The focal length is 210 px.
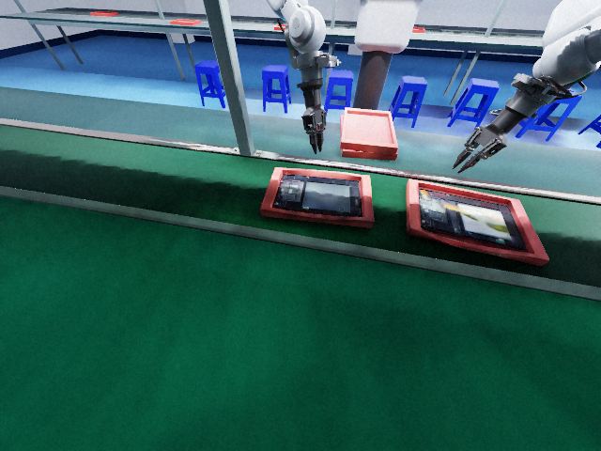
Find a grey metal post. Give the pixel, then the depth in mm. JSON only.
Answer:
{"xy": [221, 19], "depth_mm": 541}

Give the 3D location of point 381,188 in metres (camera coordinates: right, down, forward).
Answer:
(0.279, -0.127, 0.735)

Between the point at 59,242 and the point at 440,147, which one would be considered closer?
the point at 59,242

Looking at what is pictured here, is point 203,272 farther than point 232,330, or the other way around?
point 203,272

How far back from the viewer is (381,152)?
0.81 meters

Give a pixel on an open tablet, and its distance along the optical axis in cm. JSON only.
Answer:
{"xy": [486, 214], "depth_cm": 63.2}

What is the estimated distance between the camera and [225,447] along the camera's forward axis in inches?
12.93

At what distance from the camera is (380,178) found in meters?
0.77

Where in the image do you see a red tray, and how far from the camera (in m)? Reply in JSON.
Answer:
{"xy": [529, 234], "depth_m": 0.576}

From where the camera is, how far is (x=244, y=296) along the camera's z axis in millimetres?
481

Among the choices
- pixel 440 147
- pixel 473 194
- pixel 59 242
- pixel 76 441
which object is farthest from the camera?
pixel 440 147

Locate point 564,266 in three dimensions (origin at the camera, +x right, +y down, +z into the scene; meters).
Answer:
(0.674, 0.104, 0.547)

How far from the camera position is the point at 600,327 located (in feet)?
1.47

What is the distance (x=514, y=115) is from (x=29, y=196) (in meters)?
1.40

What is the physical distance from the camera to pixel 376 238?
1.960ft

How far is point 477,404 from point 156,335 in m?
0.60

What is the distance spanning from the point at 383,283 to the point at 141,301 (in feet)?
1.80

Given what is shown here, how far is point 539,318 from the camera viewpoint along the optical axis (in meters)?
0.46

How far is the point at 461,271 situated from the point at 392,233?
0.18 m

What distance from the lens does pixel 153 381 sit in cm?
38.0
